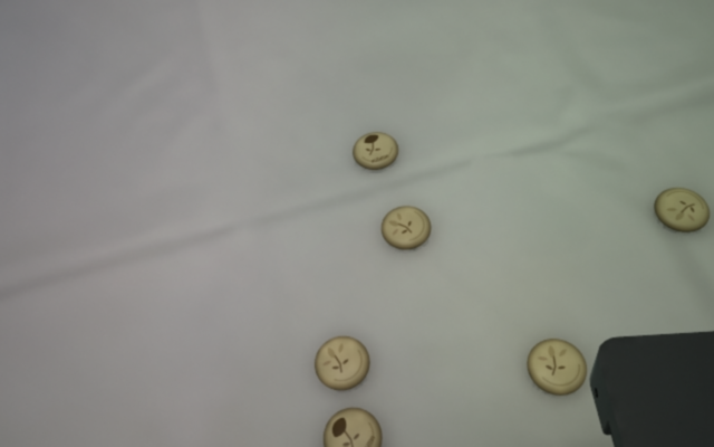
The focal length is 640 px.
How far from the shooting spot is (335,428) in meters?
0.270

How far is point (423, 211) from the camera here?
32.3 centimetres

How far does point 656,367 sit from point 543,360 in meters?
0.127

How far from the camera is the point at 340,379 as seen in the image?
28.1 centimetres

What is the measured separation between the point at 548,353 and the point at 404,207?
9.9 cm

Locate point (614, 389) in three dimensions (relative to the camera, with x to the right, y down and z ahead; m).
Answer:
(0.060, 0.039, 0.149)

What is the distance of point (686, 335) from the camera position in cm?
15.6

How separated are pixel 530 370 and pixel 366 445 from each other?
77 mm

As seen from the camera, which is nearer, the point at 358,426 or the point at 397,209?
the point at 358,426

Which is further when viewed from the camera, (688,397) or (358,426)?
(358,426)

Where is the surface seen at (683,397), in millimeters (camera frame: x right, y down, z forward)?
(75, 40, 146)

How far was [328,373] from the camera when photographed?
0.283m

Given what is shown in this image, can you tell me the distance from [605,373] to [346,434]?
14.3 centimetres

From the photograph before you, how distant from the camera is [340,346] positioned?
0.947 ft

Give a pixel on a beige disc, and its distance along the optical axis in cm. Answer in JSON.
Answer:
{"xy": [374, 153], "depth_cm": 34.3}

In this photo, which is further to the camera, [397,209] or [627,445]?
[397,209]

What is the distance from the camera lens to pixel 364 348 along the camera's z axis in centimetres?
28.8

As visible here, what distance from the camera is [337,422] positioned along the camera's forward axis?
27.1cm
